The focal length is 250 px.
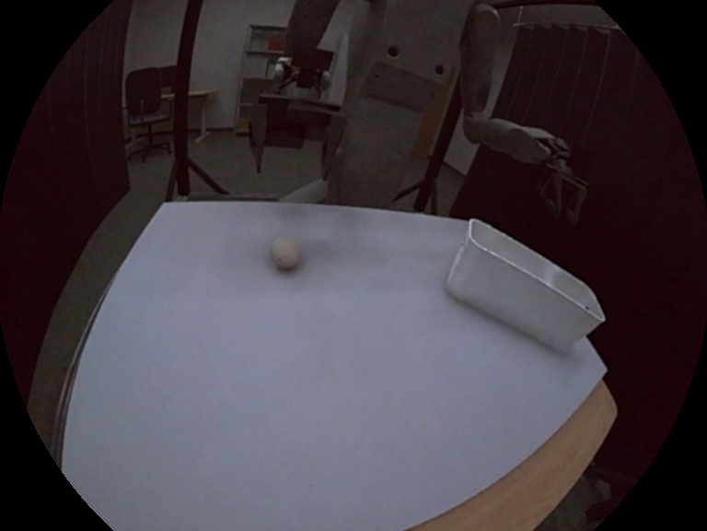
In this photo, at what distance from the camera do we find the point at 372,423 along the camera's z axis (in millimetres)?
185

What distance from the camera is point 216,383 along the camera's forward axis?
0.178 meters

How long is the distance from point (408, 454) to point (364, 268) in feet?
0.799

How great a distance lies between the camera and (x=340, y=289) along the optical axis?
1.002 ft

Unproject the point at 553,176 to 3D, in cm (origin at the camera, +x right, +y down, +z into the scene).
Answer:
(36.9, -16.4, 32.8)

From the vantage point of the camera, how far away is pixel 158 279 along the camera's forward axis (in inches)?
9.46

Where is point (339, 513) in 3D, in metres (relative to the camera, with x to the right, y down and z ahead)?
(-0.011, 0.186, 0.117)

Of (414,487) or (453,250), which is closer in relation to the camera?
(414,487)

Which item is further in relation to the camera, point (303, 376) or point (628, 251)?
point (628, 251)

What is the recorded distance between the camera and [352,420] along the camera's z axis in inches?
7.24

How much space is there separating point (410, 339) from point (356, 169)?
479 mm

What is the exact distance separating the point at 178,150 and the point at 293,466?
187.1 cm

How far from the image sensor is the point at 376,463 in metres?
0.156

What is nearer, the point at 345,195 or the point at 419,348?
the point at 419,348

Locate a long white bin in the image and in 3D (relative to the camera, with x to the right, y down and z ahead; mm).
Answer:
(540, 291), at (254, 36, 266)

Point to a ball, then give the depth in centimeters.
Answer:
(288, 253), 28.8 centimeters

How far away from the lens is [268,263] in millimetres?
312

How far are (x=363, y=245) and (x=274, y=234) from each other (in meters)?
0.140

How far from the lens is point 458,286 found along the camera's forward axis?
0.326 meters
